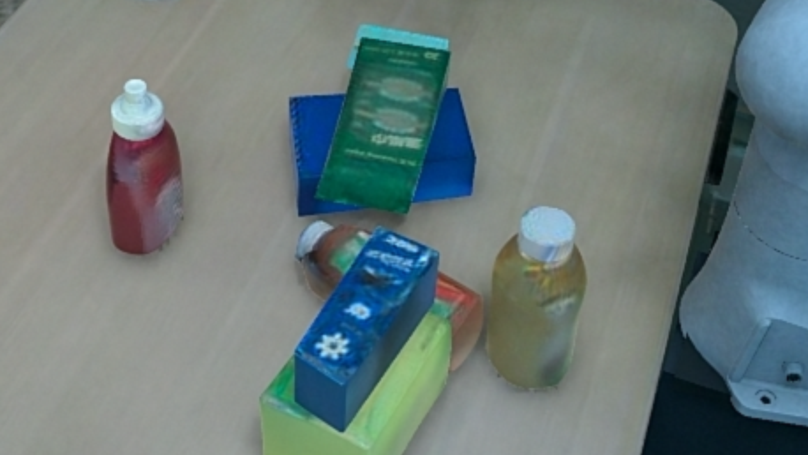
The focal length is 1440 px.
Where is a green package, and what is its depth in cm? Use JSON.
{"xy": [385, 145], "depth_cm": 120.1}
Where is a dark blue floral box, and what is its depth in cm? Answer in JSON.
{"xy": [406, 277], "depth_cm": 102.1}
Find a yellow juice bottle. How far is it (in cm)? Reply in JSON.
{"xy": [549, 298], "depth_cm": 105.7}
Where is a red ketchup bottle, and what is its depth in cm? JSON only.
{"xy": [129, 170], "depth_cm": 114.1}
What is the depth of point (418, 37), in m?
1.347
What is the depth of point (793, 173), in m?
1.010
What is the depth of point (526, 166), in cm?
131.5
